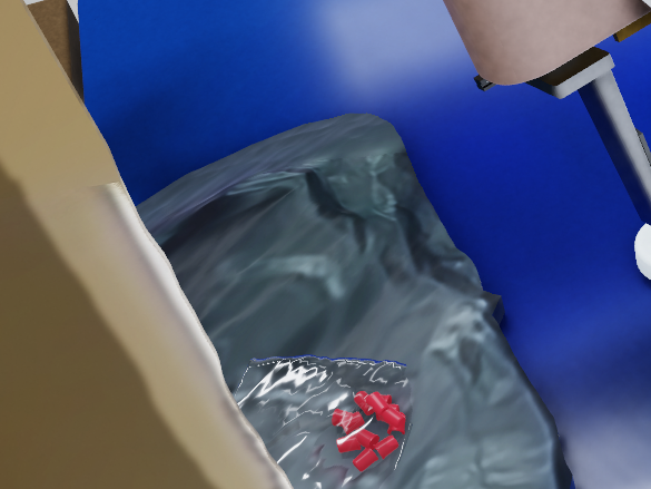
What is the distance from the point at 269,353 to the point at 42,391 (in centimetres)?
37.5

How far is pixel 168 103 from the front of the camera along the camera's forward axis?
0.914m

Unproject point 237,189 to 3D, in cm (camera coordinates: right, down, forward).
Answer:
(-4.6, -2.8, 81.5)

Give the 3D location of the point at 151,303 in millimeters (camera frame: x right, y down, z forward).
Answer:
(-41, 14, 368)

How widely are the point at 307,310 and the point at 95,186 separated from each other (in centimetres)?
44.5

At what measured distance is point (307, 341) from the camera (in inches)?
30.22

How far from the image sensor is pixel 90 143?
31.9cm

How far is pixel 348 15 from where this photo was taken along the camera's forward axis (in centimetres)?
92.3

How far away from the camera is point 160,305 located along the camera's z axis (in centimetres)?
36.9

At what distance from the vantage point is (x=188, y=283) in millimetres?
781

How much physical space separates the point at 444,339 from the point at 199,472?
12.97 inches

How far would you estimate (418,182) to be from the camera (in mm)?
839

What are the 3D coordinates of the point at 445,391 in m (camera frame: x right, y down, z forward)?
(0.057, 0.070, 0.737)

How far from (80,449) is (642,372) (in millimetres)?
389

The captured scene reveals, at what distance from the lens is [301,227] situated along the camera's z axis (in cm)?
79.2

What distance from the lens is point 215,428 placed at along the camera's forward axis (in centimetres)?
41.9
